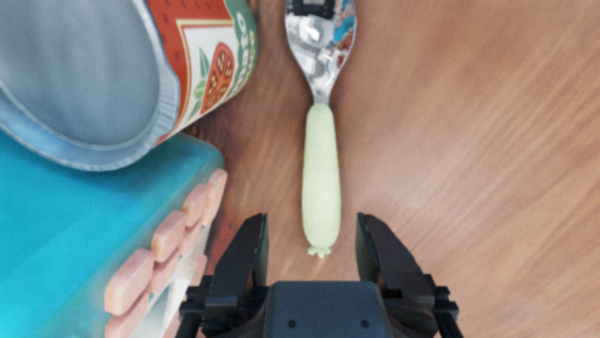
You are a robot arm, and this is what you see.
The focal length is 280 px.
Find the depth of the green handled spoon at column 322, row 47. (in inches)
5.3 inches
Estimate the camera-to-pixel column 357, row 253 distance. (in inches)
5.4 inches
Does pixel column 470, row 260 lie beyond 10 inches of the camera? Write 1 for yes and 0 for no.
0
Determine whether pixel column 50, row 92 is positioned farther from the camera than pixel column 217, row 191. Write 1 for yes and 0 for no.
0
